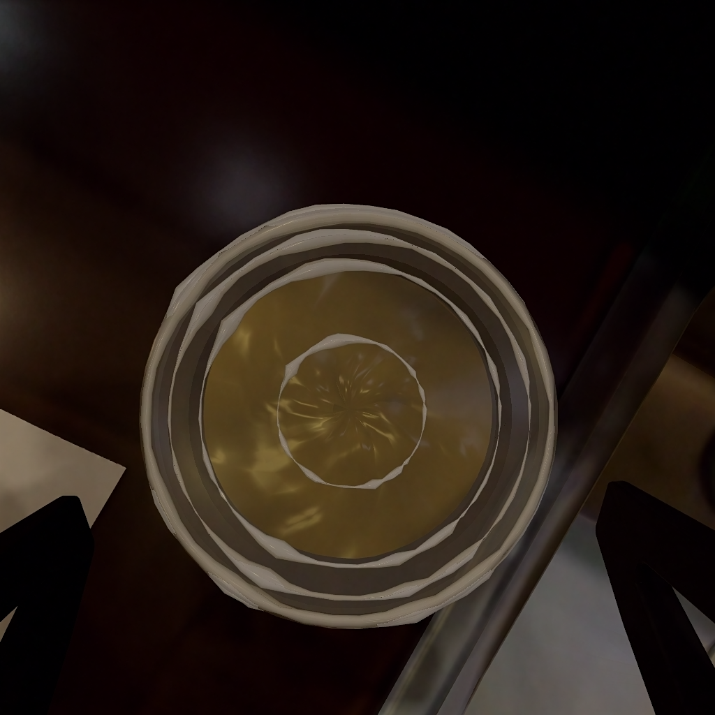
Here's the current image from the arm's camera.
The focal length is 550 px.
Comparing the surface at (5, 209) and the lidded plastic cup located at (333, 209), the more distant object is the surface at (5, 209).
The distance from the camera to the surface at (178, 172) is 202mm.
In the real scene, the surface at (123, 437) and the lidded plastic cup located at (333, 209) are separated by 125mm, point to point.
